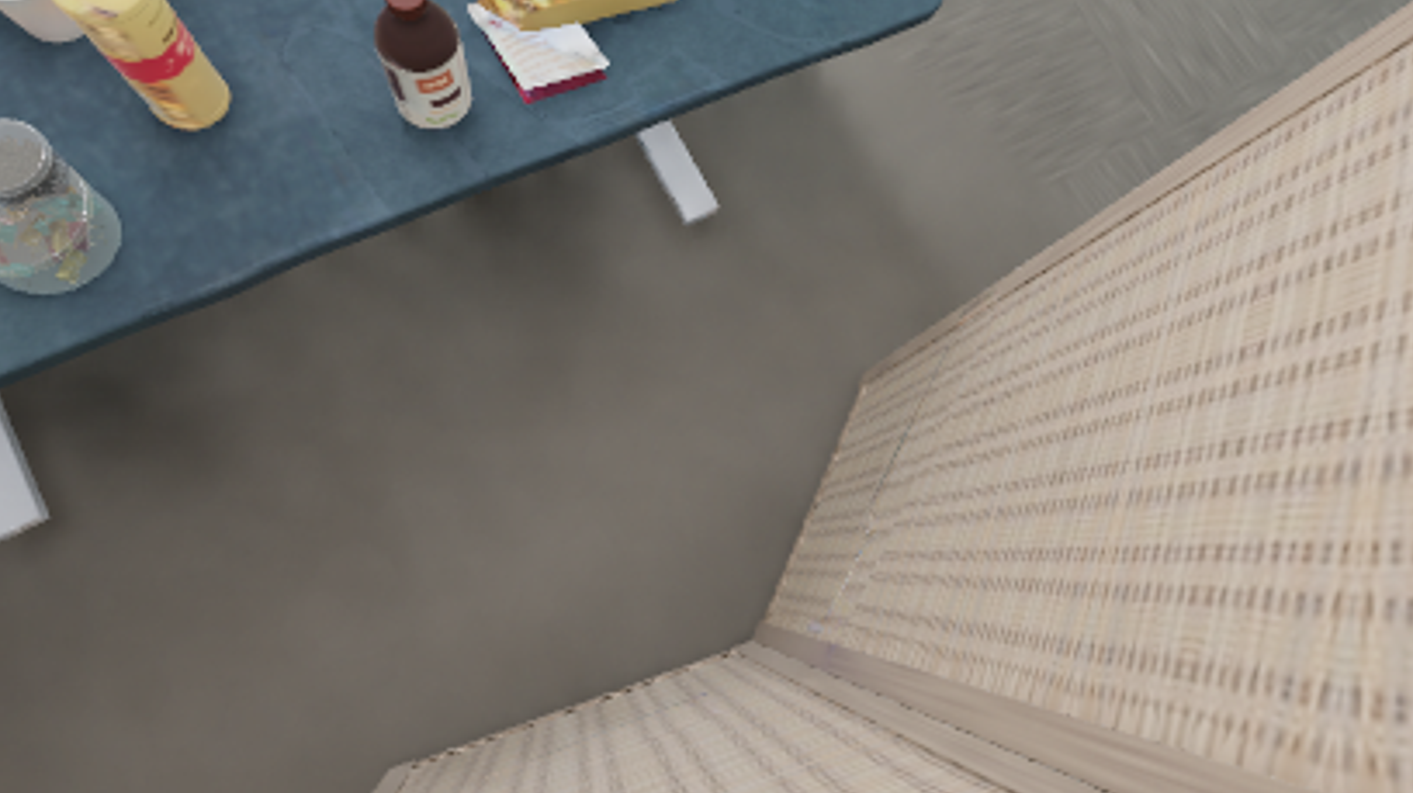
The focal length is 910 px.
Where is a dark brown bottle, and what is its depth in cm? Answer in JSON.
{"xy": [410, 50], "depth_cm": 76.3}
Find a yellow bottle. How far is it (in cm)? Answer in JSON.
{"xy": [167, 84], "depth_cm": 76.0}
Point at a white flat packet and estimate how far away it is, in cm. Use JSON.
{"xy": [559, 50], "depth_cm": 92.6}
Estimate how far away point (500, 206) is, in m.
1.638
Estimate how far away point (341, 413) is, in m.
1.468
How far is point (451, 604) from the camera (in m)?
1.424
